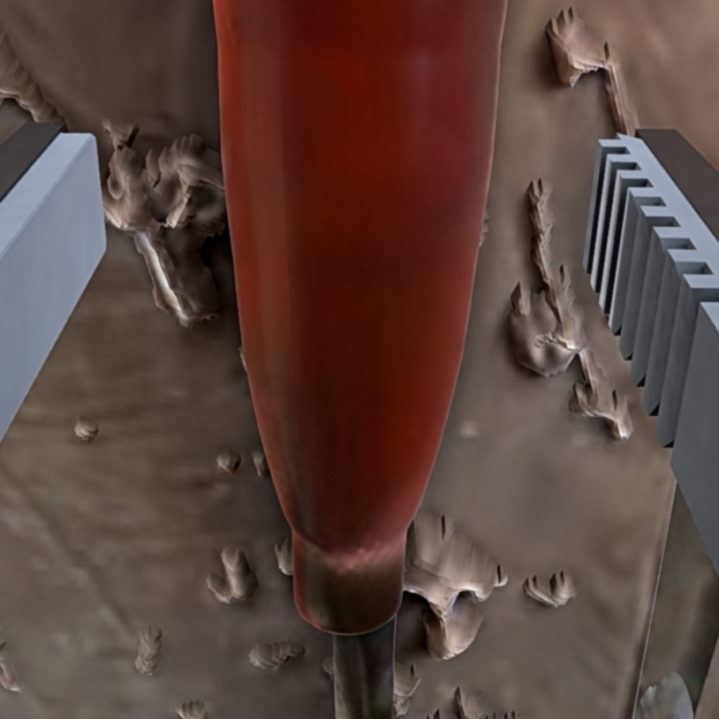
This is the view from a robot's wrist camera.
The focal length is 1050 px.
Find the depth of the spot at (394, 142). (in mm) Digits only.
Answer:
105
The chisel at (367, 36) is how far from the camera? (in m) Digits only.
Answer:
0.101
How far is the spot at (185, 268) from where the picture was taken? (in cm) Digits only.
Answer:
13.5
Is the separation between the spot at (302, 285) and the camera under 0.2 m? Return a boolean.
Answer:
true
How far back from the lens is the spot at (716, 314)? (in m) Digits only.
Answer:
0.063
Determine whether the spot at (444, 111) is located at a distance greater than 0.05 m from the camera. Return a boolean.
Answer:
true
